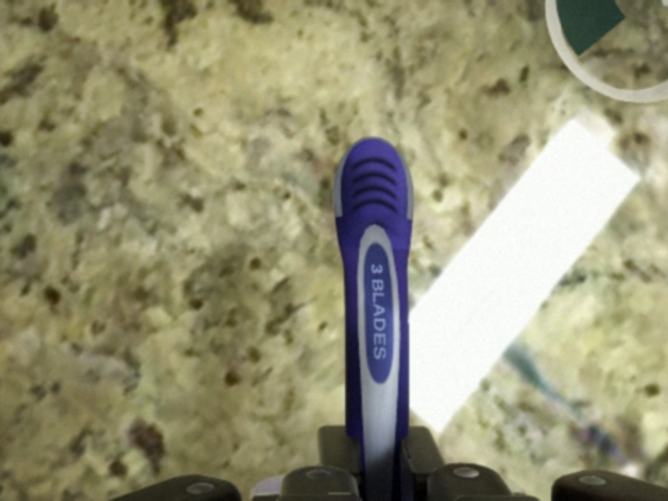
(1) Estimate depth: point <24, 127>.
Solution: 9.7 in
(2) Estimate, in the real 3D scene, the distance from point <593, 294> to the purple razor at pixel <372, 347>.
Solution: 4.6 in
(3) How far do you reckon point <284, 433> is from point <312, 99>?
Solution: 3.9 in
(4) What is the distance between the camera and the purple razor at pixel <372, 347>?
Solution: 6.7 in
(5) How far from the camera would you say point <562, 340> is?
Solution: 10.2 in
